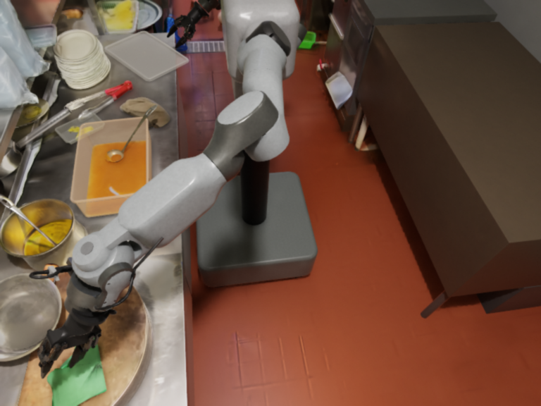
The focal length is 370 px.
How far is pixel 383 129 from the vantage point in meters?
2.068

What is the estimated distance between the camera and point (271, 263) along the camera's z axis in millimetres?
1757

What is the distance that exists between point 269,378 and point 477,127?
1.440 metres

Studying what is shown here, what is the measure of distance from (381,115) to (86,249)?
184.1 cm

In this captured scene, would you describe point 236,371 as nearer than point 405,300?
Yes

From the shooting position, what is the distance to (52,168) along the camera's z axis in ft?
4.350

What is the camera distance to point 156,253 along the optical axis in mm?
1144

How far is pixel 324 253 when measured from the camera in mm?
2082

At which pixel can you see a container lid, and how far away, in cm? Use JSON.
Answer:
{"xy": [144, 58], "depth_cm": 174.9}

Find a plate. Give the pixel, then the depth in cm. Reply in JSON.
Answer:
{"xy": [77, 48], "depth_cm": 153.4}

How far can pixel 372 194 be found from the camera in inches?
92.55

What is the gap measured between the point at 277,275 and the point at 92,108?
113.4cm

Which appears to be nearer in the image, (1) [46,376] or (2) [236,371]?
(1) [46,376]

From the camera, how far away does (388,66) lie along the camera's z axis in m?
1.940

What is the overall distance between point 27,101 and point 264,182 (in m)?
0.899

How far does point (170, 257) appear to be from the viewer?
1138 mm

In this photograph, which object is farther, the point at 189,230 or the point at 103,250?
the point at 189,230

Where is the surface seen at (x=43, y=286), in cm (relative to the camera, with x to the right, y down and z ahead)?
(-57.2, 21.0, 92.4)

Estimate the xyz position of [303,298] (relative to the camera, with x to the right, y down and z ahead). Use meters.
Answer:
(0.175, 0.499, 1.917)
